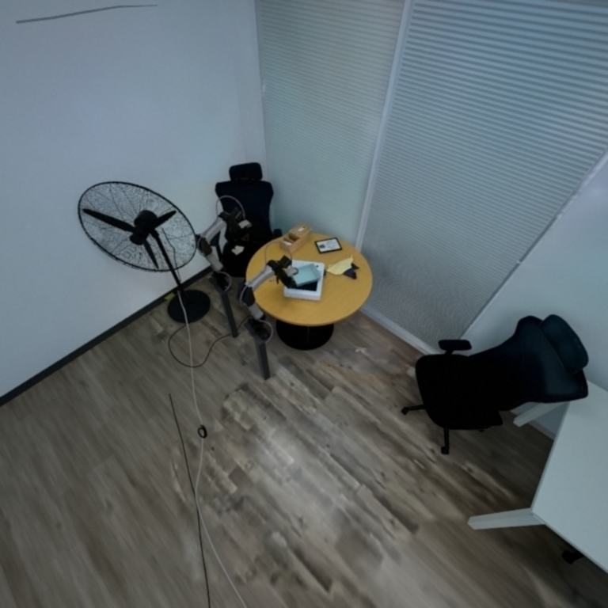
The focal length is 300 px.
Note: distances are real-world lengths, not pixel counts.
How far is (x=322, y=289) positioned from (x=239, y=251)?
103.6cm

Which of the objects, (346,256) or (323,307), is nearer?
(323,307)

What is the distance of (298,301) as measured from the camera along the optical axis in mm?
2255

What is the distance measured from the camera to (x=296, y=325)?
2.989 m

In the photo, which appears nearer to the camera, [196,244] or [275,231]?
[196,244]

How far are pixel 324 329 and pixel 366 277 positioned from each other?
776mm

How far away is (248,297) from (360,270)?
1129 mm

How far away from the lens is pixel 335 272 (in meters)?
2.431

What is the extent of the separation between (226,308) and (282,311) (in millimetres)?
603

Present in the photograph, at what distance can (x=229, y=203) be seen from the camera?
2.968 metres

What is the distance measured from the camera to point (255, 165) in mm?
2834

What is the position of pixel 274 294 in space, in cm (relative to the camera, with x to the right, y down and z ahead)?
(-22.4, -6.9, 228.7)

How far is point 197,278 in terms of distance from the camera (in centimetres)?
333.2

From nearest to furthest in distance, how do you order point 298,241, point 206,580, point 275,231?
point 206,580
point 298,241
point 275,231

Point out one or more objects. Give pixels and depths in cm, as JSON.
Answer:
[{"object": "wicker tissue box", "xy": [294, 245], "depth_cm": 256.5}]

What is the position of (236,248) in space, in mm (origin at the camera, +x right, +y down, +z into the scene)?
(-658, -542, 2940)

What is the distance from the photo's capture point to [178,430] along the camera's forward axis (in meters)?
2.366

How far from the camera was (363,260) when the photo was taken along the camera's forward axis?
254.8 cm
